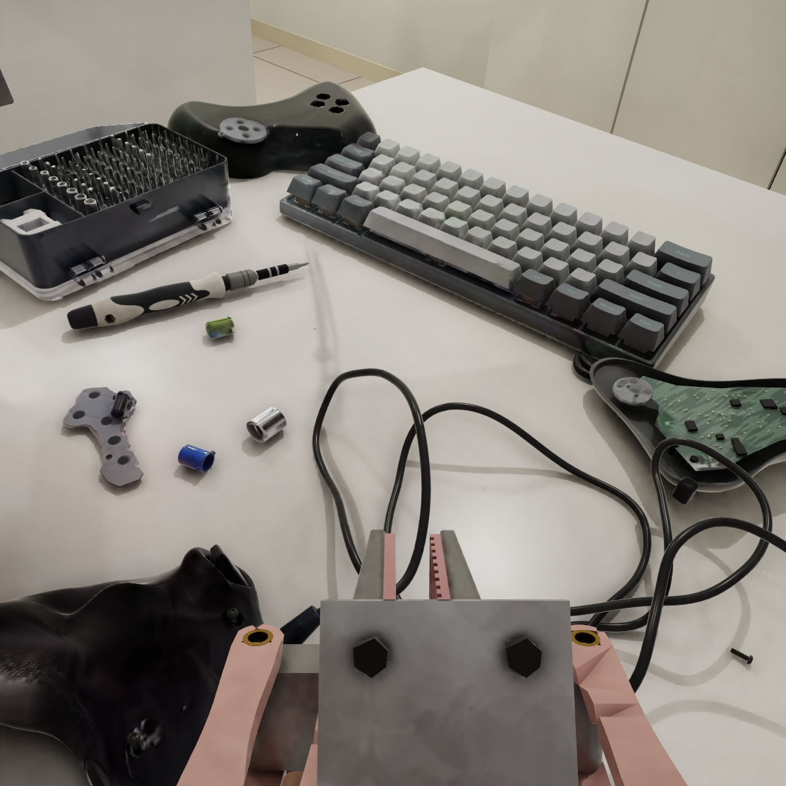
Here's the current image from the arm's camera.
Query: Am I, at my fingertips, closer than 5 centimeters to the black cable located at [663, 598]? Answer yes or no.
Result: no
Query: Left or right of the claw is the grey keyboard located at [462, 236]?
Result: right
Query: Tell me how to nudge the arm so it's aiming right at the black screwdriver bit case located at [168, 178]. Use centimeters. Number only. Use signs: + is left and up.
Result: (16.2, 13.0)
Query: sideways offset the small silver cylinder located at [266, 428] vs gripper
Use centimeters. Number only. Positive means left.
Result: 7.0
Query: Figure out if the end effector must move up or down in its own image frame to point at the grey keyboard.
Result: up
Query: how far till the fingertips are even with the small grey disc located at [637, 396]
Use centimeters. Number only.
Result: 18.4
